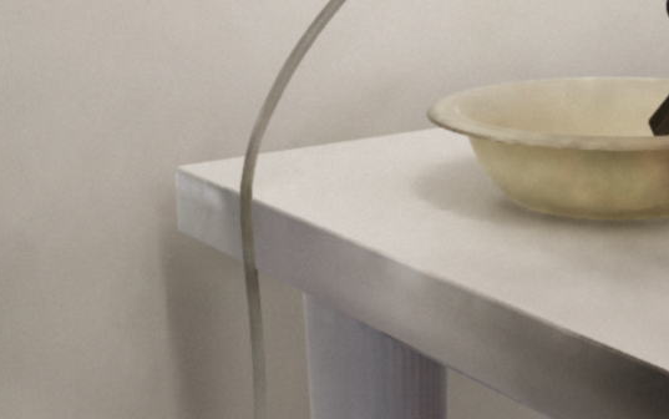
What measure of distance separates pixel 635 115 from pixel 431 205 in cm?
12.2

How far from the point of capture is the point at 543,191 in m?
0.597

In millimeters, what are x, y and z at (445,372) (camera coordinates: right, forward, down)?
(54, 724, 79)

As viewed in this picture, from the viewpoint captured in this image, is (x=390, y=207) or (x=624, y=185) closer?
(x=624, y=185)

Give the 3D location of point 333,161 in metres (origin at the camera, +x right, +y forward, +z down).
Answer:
(-0.001, 0.721, -0.023)

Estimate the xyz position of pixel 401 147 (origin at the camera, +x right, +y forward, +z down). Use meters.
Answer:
(0.034, 0.747, -0.031)

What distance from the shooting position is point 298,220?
24.31 inches

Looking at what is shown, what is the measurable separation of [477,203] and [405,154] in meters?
0.108

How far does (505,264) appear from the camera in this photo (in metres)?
0.542

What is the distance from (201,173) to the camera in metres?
0.704

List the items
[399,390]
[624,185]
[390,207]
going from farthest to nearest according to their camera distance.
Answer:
1. [399,390]
2. [390,207]
3. [624,185]

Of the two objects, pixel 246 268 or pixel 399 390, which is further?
pixel 399 390

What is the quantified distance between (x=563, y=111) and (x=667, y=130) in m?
0.110

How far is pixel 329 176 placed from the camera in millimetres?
690

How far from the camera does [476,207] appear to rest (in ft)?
2.049

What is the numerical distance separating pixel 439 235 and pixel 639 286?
9.9 cm

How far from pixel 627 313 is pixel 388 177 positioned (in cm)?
21.8

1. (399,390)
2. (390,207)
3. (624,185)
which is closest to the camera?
(624,185)

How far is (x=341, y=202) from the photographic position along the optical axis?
641mm

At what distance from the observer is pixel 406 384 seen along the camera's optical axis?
704 millimetres

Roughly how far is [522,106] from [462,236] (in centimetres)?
12.5

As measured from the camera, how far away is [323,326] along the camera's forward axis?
2.314 ft
